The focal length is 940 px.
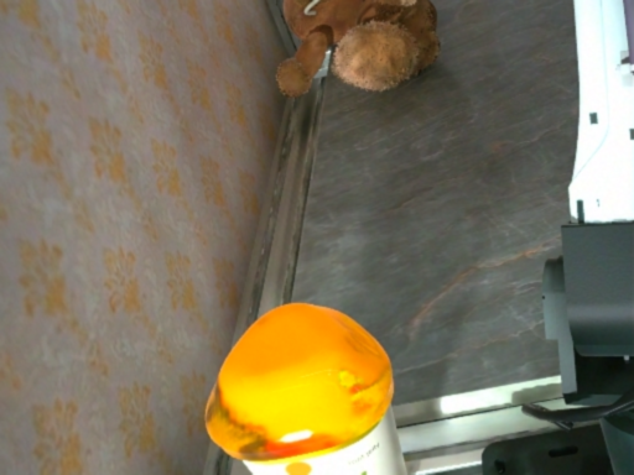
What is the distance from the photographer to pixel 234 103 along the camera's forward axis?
954mm

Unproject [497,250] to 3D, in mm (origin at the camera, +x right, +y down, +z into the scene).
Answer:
(130, 9, 676)

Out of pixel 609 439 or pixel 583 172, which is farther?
pixel 609 439

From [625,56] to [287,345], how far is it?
0.216m

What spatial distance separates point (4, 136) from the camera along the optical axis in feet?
1.771

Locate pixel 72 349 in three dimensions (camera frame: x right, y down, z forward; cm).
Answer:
(-14.6, 6.7, 55.8)

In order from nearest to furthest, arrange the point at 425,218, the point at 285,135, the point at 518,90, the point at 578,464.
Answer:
the point at 578,464
the point at 425,218
the point at 518,90
the point at 285,135

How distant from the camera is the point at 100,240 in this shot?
62.1cm

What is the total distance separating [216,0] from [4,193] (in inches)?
19.78

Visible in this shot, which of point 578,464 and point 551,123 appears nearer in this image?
point 578,464

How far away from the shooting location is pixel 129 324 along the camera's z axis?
2.075 feet

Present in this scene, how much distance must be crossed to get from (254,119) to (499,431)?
53.1 cm

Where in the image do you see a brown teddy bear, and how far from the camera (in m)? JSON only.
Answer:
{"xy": [405, 41], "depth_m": 0.822}

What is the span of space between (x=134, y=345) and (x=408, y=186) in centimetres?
27.5

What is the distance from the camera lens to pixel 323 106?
949 millimetres

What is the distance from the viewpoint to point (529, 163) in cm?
74.6

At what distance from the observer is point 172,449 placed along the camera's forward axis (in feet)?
2.140

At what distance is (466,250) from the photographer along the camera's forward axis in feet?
2.258
